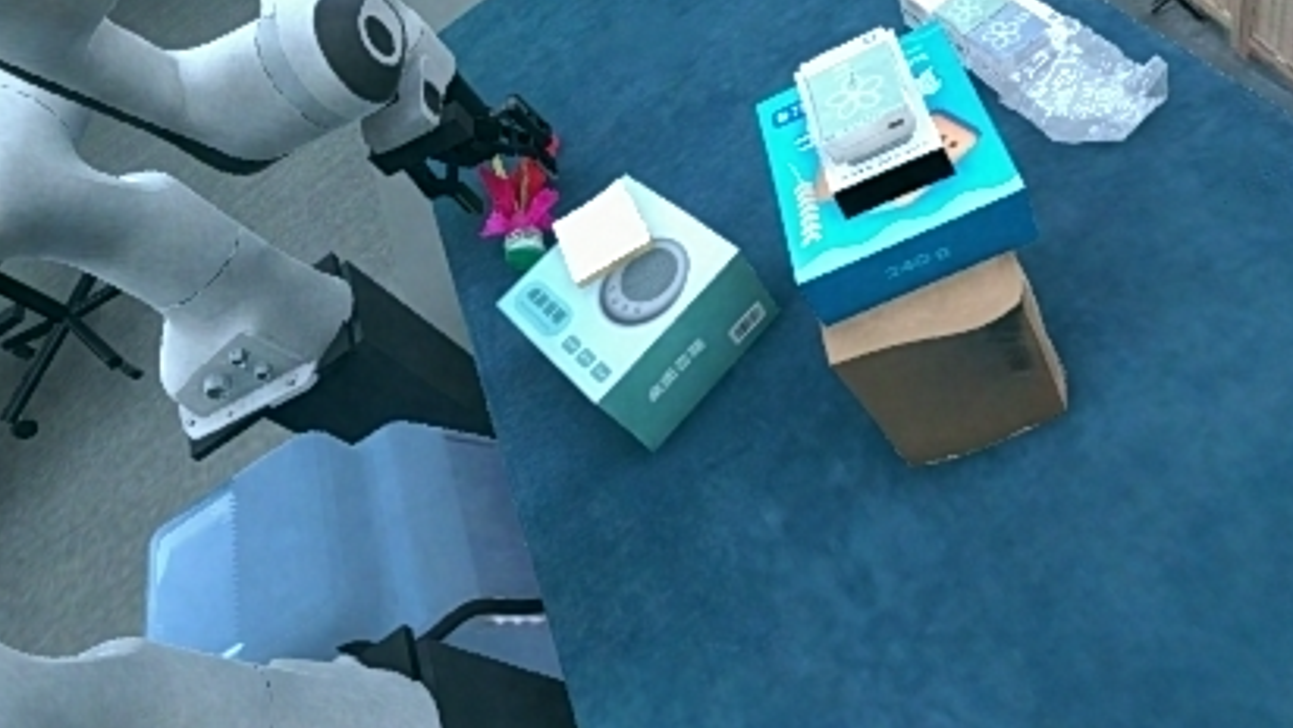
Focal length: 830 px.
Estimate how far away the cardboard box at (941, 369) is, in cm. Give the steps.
True span: about 12.1 cm
Endpoints: (860, 400), (1044, 332)
Span in the image = sqrt((1044 - 860)^2 + (400 - 332)^2) = 196 px
Depth = focal length * true span / span in the image = 830 * 12.1 / 196 = 51.2 cm
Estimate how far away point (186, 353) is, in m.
0.846
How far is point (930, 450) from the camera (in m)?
0.589
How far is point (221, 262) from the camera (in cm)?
81.1
